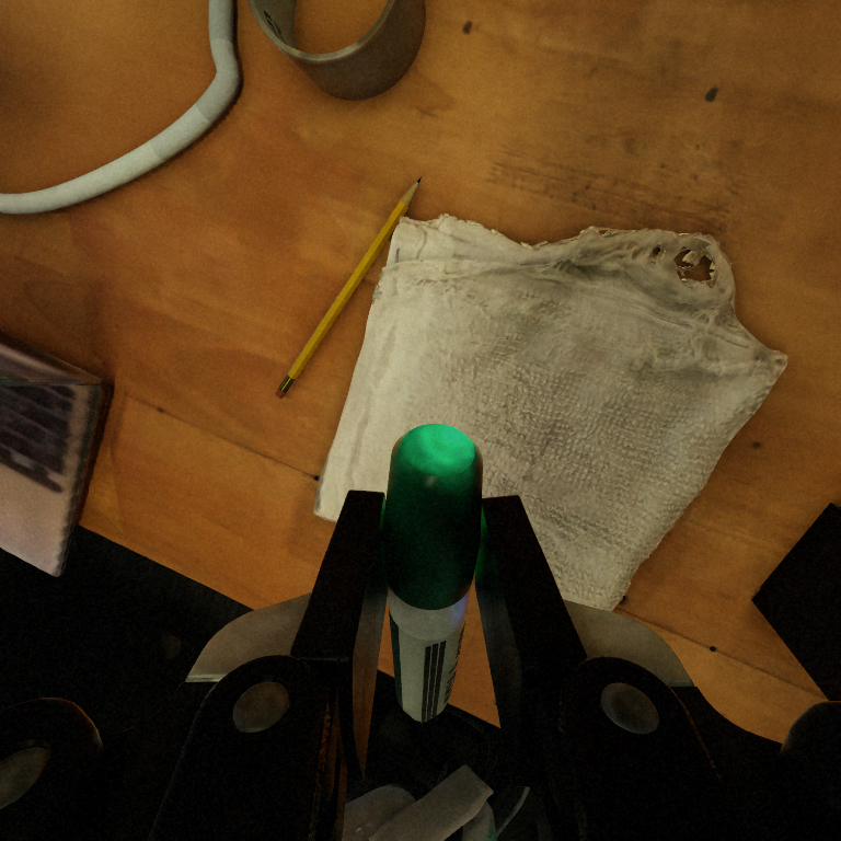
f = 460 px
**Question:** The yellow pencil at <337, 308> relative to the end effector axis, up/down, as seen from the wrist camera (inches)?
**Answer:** Up by 0.5 inches.

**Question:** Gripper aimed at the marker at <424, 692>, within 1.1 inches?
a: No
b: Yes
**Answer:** a: No

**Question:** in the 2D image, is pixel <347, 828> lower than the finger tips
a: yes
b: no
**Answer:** a: yes

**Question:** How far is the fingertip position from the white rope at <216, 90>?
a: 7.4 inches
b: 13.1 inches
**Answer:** b: 13.1 inches

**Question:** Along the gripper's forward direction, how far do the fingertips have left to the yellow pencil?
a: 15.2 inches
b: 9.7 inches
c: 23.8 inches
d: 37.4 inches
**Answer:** b: 9.7 inches

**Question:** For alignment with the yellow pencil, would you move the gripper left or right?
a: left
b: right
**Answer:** a: left

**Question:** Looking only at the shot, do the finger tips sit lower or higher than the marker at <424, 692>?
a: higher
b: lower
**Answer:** a: higher

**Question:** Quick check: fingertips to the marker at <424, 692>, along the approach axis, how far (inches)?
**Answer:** 0.4 inches.

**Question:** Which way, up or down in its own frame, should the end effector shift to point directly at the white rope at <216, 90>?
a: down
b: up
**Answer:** b: up

